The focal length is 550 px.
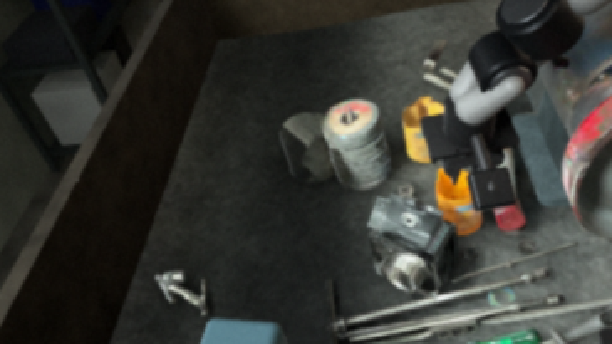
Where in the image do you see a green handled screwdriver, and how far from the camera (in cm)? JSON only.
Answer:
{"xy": [508, 341], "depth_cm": 67.2}

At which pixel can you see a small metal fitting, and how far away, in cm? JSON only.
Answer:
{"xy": [176, 276], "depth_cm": 84.5}

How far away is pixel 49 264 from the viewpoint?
678 mm

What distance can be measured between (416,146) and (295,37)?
1.824ft

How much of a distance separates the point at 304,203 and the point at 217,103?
38.5cm

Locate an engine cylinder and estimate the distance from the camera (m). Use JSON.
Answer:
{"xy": [404, 250], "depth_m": 0.709}

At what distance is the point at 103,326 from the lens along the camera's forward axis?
0.787 meters

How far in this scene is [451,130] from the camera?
0.640m

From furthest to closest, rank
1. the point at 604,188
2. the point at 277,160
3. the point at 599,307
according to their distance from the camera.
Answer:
the point at 277,160, the point at 599,307, the point at 604,188

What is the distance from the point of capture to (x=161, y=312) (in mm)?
826

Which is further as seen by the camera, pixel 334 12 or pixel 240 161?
pixel 334 12

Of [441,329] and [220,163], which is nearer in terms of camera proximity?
[441,329]

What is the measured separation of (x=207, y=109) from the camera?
1.186m

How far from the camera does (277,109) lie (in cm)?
114.5

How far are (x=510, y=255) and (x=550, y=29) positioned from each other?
1.184 ft

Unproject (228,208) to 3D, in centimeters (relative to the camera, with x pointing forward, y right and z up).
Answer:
(96.1, -13.5, -6.4)

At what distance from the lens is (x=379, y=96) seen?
3.608 feet

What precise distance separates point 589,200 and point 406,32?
0.699 metres

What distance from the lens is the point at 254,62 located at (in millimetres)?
1294

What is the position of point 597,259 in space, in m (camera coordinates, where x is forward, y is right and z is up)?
(0.736, 0.377, -0.112)
